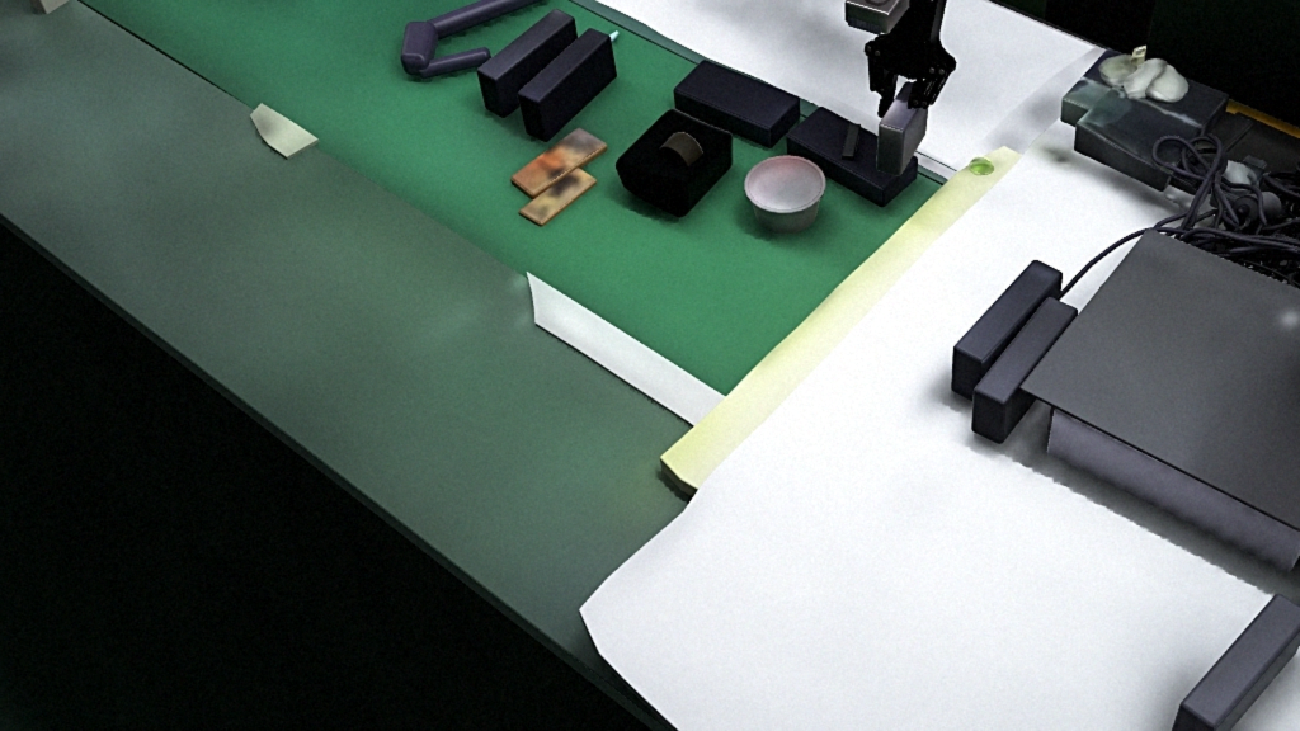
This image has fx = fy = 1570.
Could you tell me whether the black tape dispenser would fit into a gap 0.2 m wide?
yep
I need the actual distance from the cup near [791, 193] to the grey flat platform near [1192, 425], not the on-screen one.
0.51 m
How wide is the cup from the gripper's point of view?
0.08 m
